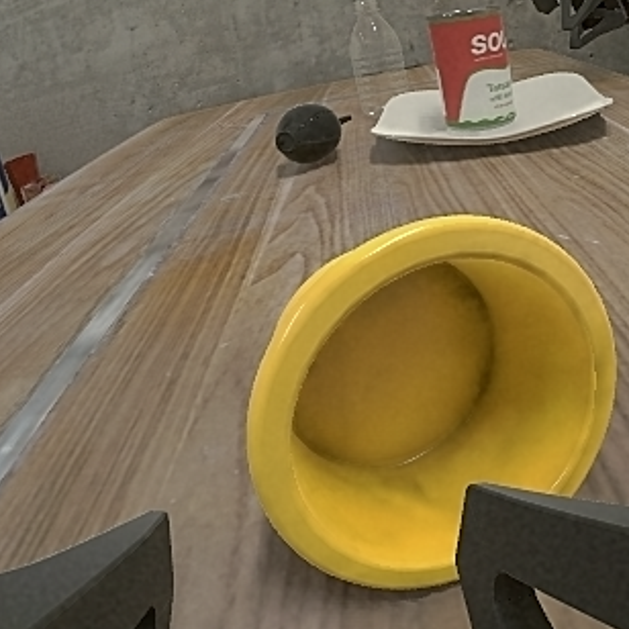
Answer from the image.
camera depth of the black air blower near (303, 125) ... 0.464 metres
further back: the surface at (280, 391) or the white plate near (564, 97) ... the white plate near (564, 97)
the surface at (595, 246)/the surface at (282, 64) closer to camera ... the surface at (595, 246)
closest between the surface at (293, 505) and the surface at (444, 127) ... the surface at (293, 505)
camera-to-surface at (90, 485) distance ... 0.187 metres
distance the white plate near (564, 97) to the black air blower near (303, 125) ... 0.261 metres
lens-to-surface at (125, 29) distance ... 0.998 metres
